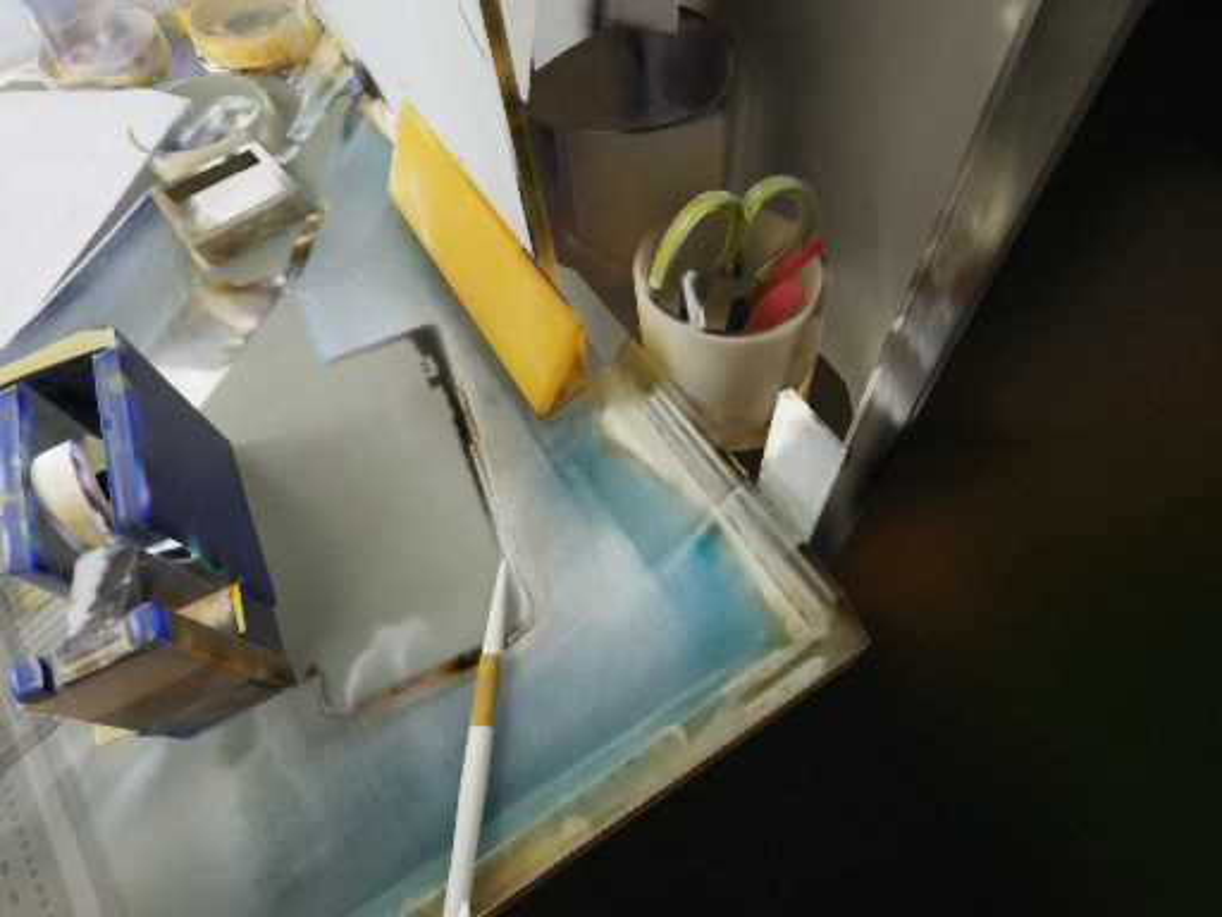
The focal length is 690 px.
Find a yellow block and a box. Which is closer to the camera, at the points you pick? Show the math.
Yellow block: at (471, 239), depth ≈ 33.0 cm
Box: at (146, 629), depth ≈ 19.0 cm
Comparison: 19.0 < 33.0
Answer: box
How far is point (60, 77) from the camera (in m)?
0.469
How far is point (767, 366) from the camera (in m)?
0.300
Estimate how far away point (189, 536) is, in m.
0.230
